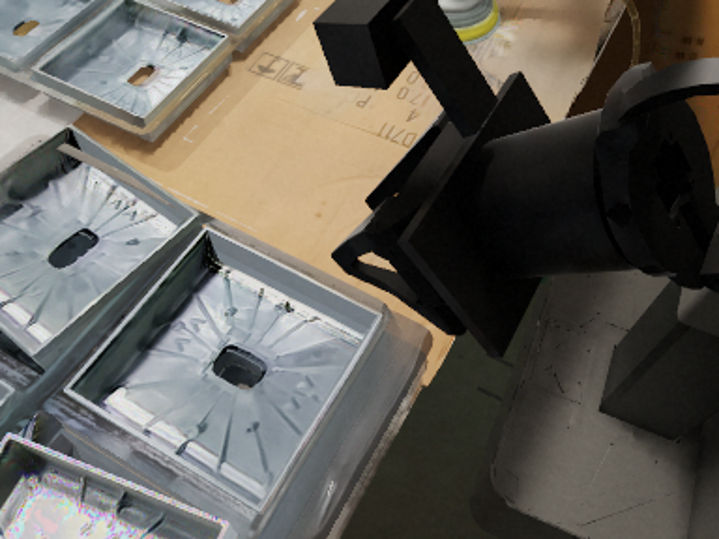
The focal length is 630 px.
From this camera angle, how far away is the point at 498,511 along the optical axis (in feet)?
3.009

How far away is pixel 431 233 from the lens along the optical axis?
225 mm

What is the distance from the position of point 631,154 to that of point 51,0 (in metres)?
0.699

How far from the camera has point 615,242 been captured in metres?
0.201

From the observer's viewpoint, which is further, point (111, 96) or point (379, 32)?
point (111, 96)

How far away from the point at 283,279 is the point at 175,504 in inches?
5.91

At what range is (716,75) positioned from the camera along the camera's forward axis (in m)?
0.157

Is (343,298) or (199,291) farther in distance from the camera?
(199,291)

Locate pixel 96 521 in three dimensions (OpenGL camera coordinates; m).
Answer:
(-0.141, -0.135, -0.341)

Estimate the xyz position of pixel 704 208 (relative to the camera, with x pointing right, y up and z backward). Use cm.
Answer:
(12.0, 2.1, -21.6)

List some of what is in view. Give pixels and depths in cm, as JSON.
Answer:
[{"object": "box", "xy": [158, 384], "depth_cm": 38.3}]

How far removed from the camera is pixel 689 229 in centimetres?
21.7

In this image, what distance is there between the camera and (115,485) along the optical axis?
0.340 m

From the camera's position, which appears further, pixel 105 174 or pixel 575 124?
pixel 105 174

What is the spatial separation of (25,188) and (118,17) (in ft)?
0.944

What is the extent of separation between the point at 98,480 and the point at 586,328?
33.53 inches

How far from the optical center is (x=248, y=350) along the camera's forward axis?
39.6cm

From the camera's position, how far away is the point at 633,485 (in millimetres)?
887
